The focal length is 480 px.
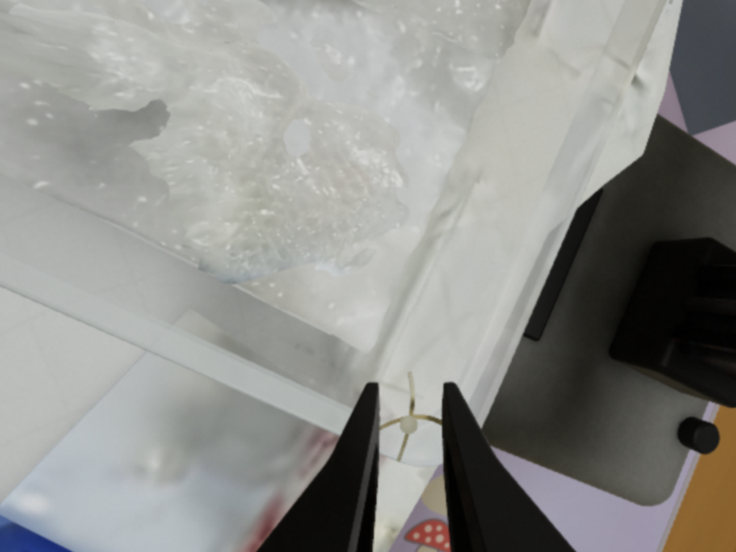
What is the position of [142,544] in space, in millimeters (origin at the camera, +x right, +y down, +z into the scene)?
(-120, 144, 266)

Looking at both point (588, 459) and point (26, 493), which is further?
point (588, 459)

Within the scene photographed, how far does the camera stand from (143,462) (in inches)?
10.56

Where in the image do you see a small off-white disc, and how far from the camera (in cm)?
[411, 422], 12.8 cm

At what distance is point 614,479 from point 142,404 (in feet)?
1.830

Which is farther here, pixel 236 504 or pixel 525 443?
pixel 525 443

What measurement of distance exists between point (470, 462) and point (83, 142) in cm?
23.4

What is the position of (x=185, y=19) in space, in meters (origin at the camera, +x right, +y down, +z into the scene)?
(-0.089, -0.127, 0.249)

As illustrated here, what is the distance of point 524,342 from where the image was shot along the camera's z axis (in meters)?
0.547

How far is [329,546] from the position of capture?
78 millimetres

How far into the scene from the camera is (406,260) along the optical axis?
27.1 centimetres

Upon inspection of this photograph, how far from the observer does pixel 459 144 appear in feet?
0.900

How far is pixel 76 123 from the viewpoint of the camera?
24.0 centimetres

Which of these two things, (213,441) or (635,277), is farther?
(635,277)

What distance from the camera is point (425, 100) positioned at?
0.269 m

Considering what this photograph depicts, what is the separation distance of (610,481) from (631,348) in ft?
0.597

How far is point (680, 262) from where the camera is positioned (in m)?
0.514

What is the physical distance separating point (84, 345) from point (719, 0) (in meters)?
0.885
